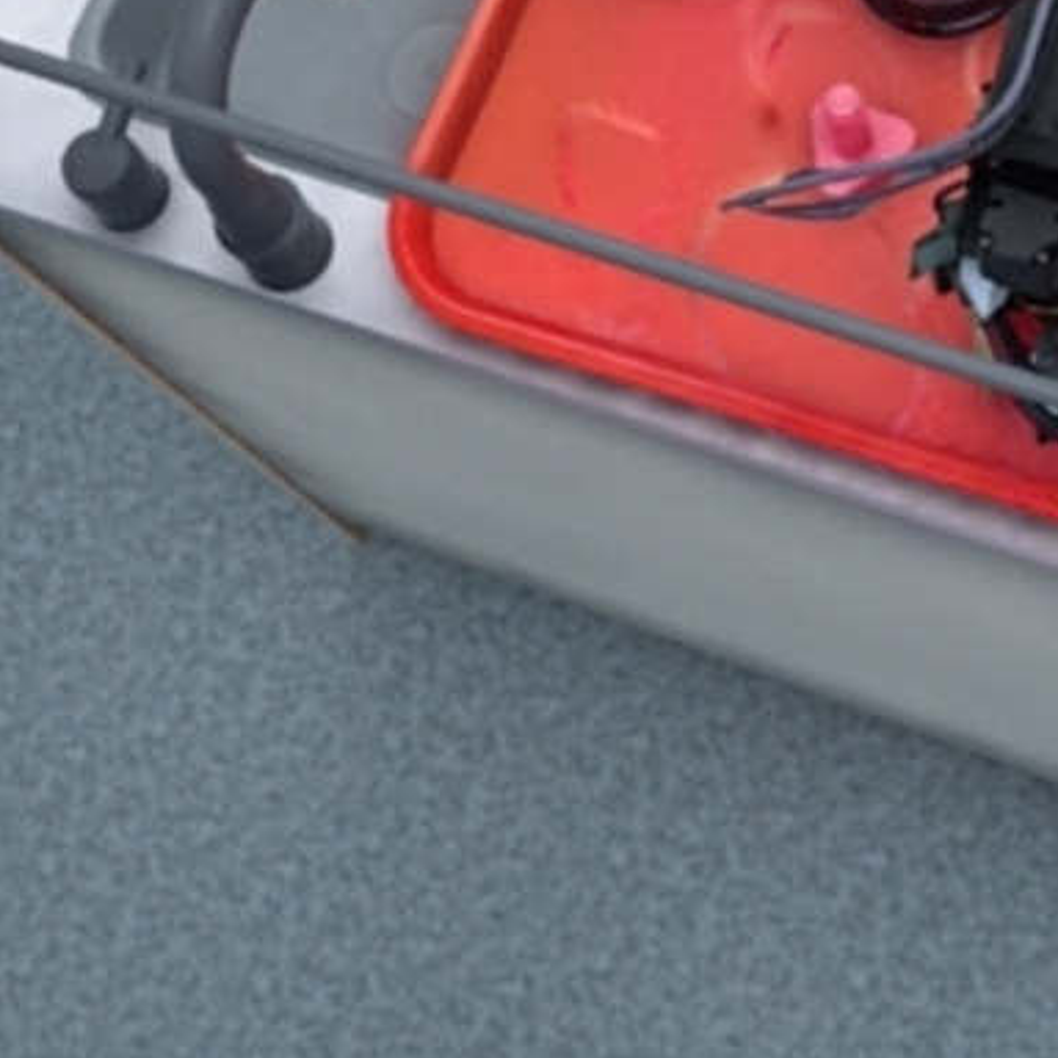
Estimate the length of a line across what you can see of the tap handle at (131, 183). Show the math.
True size ≈ 5.1 cm
Endpoints: (86, 133), (160, 215)
Size in the image = √((160 − 86)² + (215 − 133)²) = 110 px
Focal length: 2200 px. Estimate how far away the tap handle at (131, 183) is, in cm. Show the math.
Depth = focal length × true size ÷ size in the image = 2200 × 5.1 ÷ 110 = 102.0 cm
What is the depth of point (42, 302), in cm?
186.3
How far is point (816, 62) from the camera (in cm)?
100.5
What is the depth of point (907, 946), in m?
1.590
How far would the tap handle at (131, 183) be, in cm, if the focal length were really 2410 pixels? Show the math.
Depth = focal length × true size ÷ size in the image = 2410 × 5.1 ÷ 110 = 111.7 cm
